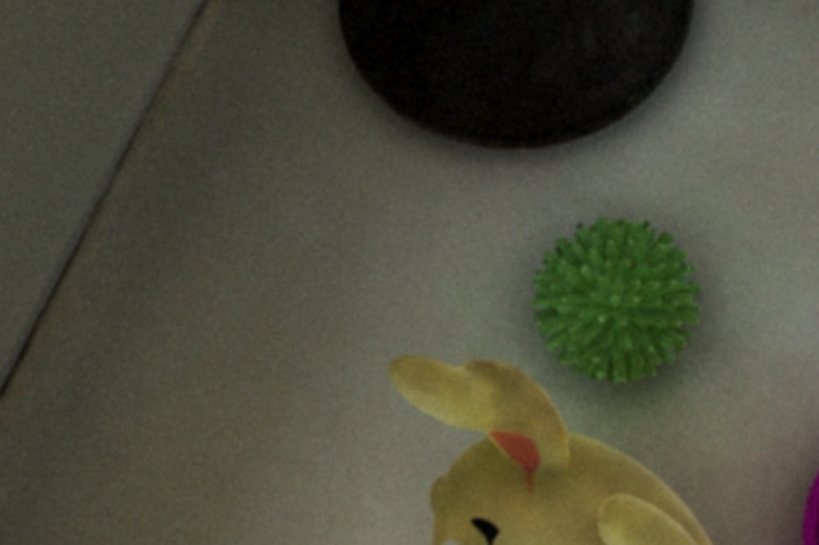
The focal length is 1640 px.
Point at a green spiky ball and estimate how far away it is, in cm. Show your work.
Position in the image: (590, 310)
Endpoints: (536, 293), (700, 309)
Size in pixels = √((700 - 536)² + (309 - 293)²) = 165 px
Physical size ≈ 3.9 cm
Depth = focal length × physical size / size in pixels = 1640 × 3.9 / 165 = 38.8 cm
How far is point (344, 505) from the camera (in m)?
0.40
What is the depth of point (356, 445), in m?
0.41
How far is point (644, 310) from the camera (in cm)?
38.0
